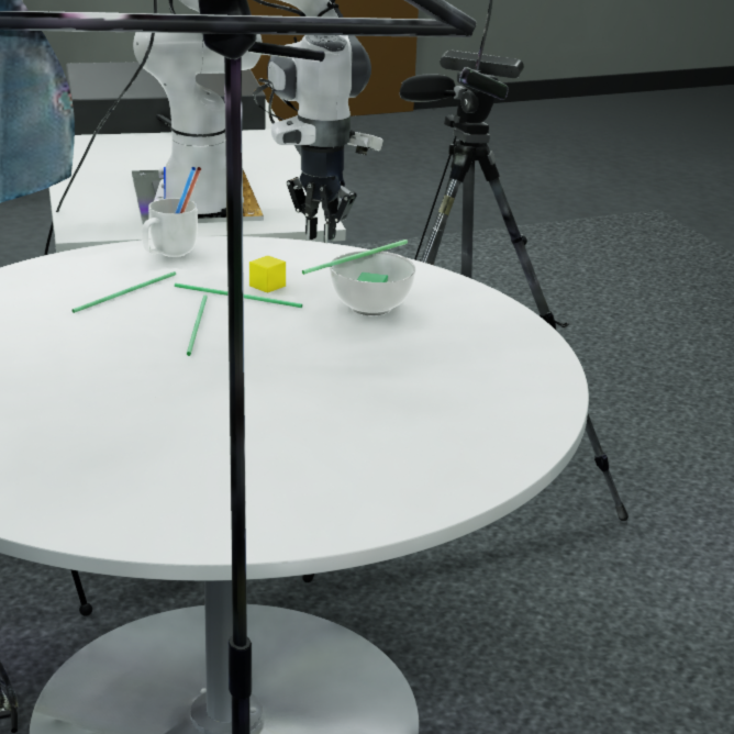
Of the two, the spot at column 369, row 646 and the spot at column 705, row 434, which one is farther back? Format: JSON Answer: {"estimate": "spot at column 705, row 434"}
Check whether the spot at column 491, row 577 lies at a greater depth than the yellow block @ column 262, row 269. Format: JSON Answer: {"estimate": true}
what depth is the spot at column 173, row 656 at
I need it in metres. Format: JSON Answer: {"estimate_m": 2.89}
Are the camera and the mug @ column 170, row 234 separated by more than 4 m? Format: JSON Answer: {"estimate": false}
